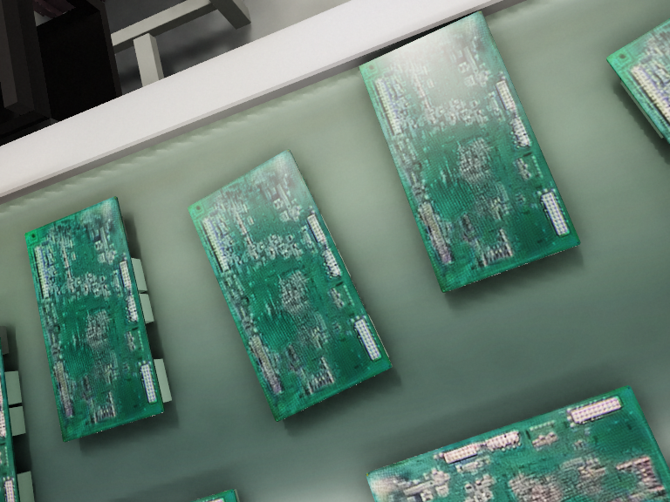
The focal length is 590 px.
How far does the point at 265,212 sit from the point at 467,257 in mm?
140

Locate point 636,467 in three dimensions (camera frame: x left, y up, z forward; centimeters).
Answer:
(-16.7, -12.0, 32.4)

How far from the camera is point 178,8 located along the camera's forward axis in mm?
1235

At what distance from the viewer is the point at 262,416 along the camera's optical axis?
1.338 feet

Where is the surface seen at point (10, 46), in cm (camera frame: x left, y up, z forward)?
(27.0, 17.0, 48.7)

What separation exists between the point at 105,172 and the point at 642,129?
389 millimetres

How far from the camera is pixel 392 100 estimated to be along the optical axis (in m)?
0.389

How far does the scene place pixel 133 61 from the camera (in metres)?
1.386

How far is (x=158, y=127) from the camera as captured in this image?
444 millimetres

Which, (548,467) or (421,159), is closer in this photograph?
(548,467)

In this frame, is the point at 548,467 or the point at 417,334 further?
the point at 417,334

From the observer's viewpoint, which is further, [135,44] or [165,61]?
[165,61]

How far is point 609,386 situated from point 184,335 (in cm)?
28.7

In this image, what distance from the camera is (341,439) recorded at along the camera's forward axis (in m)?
0.390

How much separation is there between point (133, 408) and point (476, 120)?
30.6cm

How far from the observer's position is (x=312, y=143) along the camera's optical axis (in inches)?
16.61

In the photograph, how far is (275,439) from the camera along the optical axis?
0.403 m
